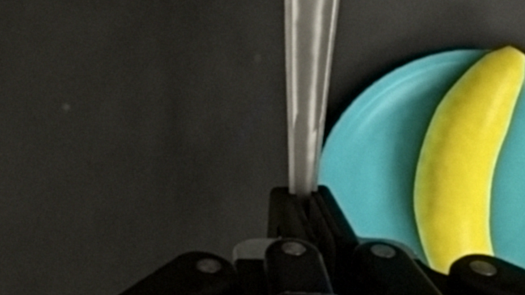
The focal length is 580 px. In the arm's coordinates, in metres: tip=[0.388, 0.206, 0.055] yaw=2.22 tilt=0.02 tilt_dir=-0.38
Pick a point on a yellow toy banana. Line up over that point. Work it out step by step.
Yellow toy banana: pixel (480, 99)
Going straight down, the gripper lands at: (274, 157)
Gap right in the image ≈ 0.059 m
Gap up in the image ≈ 0.030 m
Image right, in the arm's axes = (cos(yaw), sin(yaw)) = (cos(2.22), sin(2.22)) = (-0.605, 0.797)
Image up, in the arm's axes = (-sin(yaw), cos(yaw)) = (-0.797, -0.605)
Move = gap right · image right + gap up · image up = 0.059 · (-0.605, 0.797) + 0.030 · (-0.797, -0.605) = (-0.060, 0.029) m
New position = tip + move = (0.388, 0.206) + (-0.060, 0.029) = (0.328, 0.235) m
Length of the move = √((-0.060)² + 0.029²) = 0.067 m
Already lined up (within 0.02 m)? 0.067 ≥ 0.02, so no
